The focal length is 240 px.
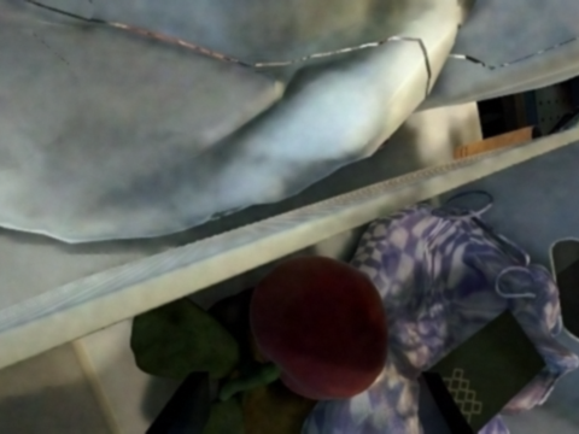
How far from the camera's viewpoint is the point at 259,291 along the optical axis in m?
0.130

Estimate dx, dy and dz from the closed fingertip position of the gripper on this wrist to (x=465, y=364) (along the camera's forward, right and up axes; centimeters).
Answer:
(3.1, 10.5, -2.9)

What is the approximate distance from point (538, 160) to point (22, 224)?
0.353 m

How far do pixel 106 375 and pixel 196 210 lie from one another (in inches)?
5.85

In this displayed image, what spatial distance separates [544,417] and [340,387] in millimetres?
280

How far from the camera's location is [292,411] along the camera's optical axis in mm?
164

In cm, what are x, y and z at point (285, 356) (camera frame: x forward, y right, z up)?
(11.4, 0.0, -6.6)

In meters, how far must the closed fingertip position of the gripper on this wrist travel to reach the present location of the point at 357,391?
0.027

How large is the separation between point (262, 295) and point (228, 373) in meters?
0.057

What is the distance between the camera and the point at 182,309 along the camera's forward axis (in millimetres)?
149

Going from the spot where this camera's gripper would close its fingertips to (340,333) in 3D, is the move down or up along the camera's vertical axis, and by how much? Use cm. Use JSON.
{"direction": "up", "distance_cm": 1.8}

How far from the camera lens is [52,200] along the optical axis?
0.437 feet

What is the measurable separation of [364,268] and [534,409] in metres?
0.246

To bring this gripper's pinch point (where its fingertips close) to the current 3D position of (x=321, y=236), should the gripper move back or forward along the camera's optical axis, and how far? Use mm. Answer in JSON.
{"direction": "back", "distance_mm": 59}

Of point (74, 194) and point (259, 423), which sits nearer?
point (74, 194)

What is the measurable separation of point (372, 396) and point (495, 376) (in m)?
0.086

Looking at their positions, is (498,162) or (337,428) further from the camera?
(337,428)

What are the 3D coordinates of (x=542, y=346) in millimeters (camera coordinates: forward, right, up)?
(146, 189, -97)

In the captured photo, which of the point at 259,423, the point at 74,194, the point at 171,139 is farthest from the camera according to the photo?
the point at 259,423

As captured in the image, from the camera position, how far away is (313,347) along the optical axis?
106mm

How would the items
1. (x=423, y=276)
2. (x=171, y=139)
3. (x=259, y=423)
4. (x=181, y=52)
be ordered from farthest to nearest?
(x=423, y=276) > (x=259, y=423) > (x=171, y=139) > (x=181, y=52)

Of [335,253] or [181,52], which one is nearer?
[181,52]

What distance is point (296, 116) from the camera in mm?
77

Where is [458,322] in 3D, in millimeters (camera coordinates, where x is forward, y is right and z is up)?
(204, 166, -102)

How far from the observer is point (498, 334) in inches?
5.82

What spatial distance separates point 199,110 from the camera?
7.7cm

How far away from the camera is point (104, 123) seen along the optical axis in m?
0.087
